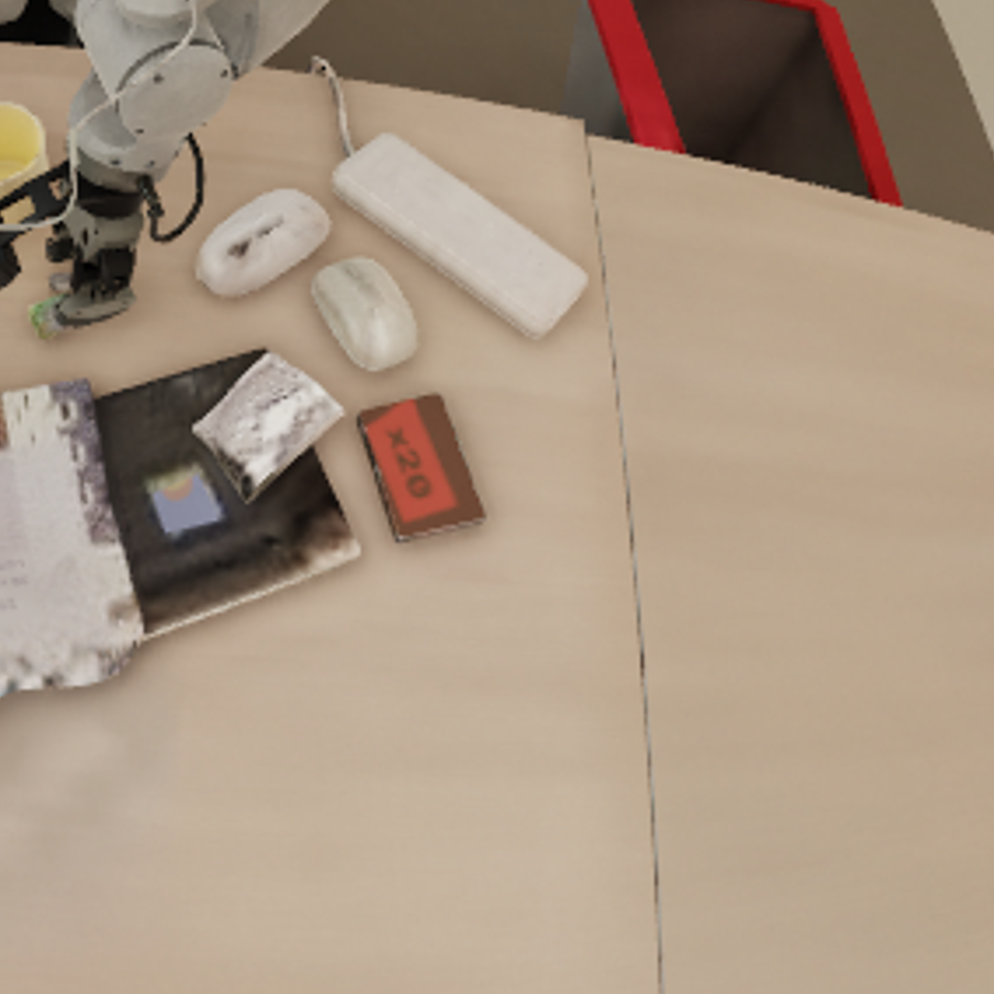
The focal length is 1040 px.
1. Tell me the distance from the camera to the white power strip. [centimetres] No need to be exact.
92 centimeters
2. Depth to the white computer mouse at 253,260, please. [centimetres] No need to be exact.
85 centimeters
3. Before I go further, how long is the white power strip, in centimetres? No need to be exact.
24 centimeters
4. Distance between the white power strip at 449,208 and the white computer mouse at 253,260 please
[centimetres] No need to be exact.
19 centimeters
